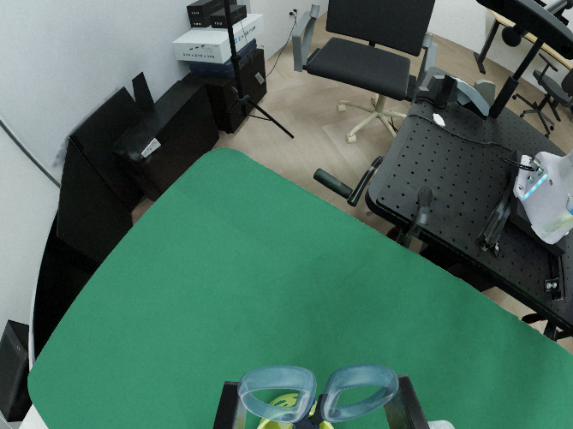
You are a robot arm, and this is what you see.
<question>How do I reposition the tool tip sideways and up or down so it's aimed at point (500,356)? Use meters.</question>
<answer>Right by 0.345m, down by 0.226m.</answer>
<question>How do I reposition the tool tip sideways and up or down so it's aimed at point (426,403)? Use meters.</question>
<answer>Right by 0.186m, down by 0.250m.</answer>
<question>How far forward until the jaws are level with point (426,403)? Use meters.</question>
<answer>0.095m.</answer>
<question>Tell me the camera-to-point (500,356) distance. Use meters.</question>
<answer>0.277m.</answer>
